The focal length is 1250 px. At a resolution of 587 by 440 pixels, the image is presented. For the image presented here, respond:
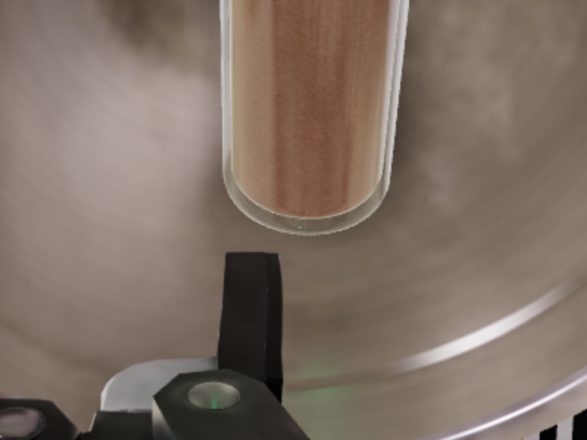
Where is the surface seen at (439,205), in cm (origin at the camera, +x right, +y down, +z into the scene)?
(3.7, -0.4, 32.0)

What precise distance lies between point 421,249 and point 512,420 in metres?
0.05

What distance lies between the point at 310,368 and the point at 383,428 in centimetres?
2.4

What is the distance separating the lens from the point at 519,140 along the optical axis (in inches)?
12.16

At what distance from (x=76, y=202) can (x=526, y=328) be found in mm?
112

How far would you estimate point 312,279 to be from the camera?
12.71 inches

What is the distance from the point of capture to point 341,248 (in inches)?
12.81

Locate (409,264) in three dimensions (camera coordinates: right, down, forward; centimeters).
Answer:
(2.9, 1.1, 31.9)

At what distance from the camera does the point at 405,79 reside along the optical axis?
32.1cm

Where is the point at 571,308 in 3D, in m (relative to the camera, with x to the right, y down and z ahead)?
(0.063, 0.020, 0.291)

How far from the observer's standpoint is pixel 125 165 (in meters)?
0.32

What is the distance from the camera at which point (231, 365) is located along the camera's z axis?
5.19 inches

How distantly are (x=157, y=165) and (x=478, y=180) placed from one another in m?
0.08

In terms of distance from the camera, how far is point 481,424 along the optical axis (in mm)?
292

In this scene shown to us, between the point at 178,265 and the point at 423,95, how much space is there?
7.6cm

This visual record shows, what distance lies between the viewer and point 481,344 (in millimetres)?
303

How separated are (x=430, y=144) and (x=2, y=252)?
4.41 inches

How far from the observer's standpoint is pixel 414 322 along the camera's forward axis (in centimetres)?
31.2
